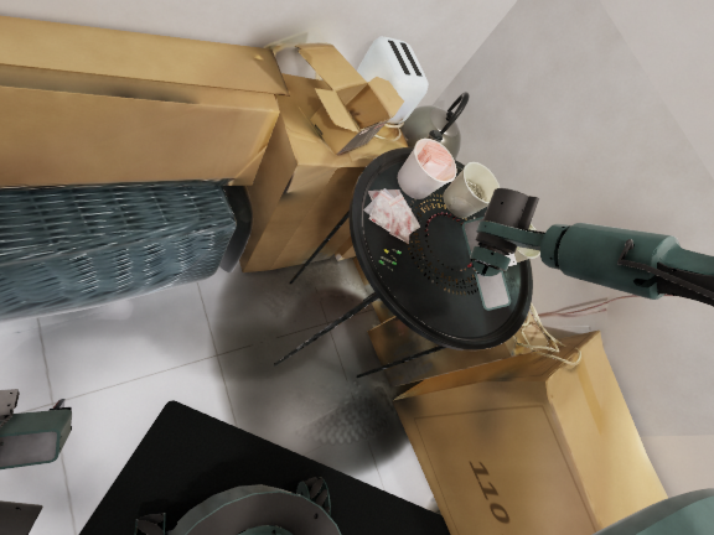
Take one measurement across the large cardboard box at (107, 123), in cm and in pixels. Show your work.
True size ≈ 32.4 cm
Edge pixels: (107, 28), (107, 188)
Size in pixels = 188 - 28 = 160 px
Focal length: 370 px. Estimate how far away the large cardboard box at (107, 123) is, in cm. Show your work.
Distance = focal length × true size / size in pixels = 370 × 32.4 / 160 = 74.9 cm
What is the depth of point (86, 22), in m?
0.656
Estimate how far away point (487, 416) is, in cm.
109.0
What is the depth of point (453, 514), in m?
1.347
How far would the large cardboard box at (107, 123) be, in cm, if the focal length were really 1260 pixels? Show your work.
Distance = focal length × true size / size in pixels = 1260 × 32.4 / 160 = 255.2 cm
